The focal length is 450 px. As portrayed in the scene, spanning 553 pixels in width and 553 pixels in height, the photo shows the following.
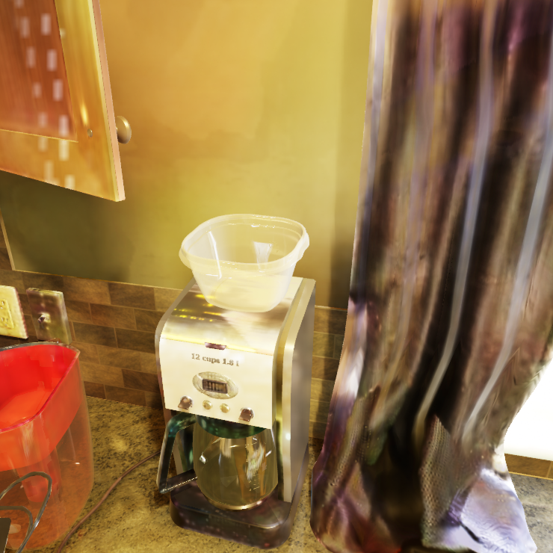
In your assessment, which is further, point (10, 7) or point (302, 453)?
point (302, 453)

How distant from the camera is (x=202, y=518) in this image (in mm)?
676

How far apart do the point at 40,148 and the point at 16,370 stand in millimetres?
369

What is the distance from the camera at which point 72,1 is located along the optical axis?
1.404 ft

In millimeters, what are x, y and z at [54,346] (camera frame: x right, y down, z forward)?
(-354, 112, 716)

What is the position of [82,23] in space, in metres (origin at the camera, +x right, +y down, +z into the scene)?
(-0.186, -0.242, 0.429)

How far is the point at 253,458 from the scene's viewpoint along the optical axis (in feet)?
2.082

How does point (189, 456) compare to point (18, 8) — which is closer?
point (18, 8)

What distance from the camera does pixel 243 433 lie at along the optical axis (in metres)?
0.619

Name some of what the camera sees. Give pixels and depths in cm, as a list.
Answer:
- plastic container (264, 246): 67.6 cm

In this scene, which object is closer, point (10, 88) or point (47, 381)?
point (10, 88)

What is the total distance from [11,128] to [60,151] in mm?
132

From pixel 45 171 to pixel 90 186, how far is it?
0.325 feet

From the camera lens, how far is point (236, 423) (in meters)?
0.612

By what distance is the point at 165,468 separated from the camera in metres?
0.648

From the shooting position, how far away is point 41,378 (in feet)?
2.415

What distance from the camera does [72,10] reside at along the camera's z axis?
0.433 meters
